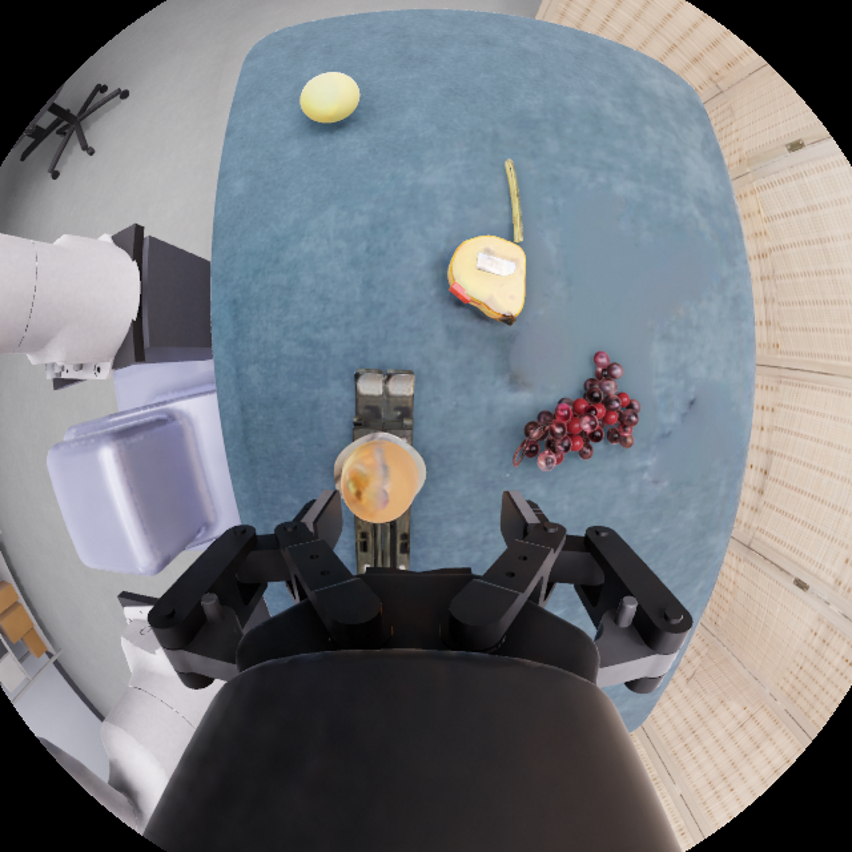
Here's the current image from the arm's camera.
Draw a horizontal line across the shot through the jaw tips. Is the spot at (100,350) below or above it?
above

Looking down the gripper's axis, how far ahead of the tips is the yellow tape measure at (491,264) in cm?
14.5 cm

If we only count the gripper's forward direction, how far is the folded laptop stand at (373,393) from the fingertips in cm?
16.3 cm

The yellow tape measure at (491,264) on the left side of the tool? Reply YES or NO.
NO

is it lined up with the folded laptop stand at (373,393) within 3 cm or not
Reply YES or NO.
NO

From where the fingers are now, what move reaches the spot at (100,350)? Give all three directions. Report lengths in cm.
35.5 cm to the left, 10.2 cm up, 11.1 cm forward

